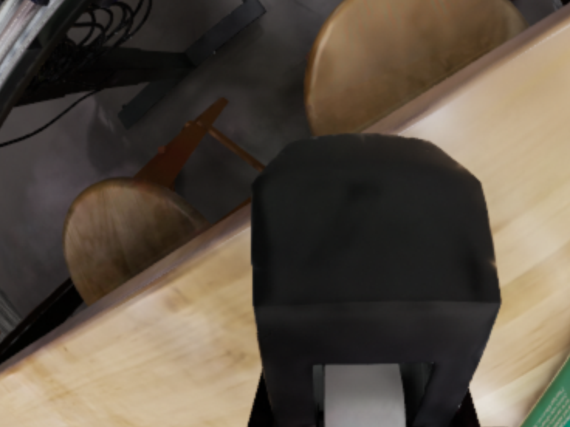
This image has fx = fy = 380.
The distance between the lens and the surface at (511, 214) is 15.3 cm.
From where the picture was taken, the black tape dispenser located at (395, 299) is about 6.1 cm away.
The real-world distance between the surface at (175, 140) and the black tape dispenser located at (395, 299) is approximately 78.4 cm.
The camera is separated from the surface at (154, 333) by 21.0 cm.
